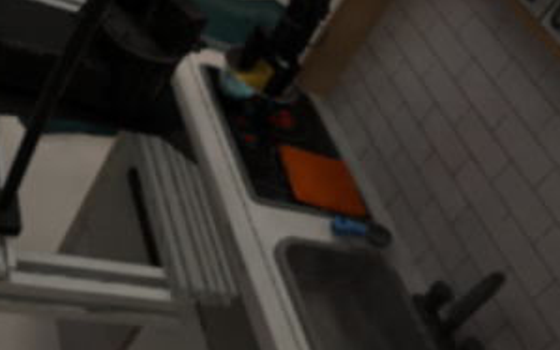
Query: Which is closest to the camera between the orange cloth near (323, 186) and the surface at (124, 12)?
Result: the surface at (124, 12)
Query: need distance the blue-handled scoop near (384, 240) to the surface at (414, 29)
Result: 30 cm
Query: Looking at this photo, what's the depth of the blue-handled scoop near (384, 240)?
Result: 101 cm
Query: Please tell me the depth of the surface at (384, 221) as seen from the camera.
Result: 107 cm
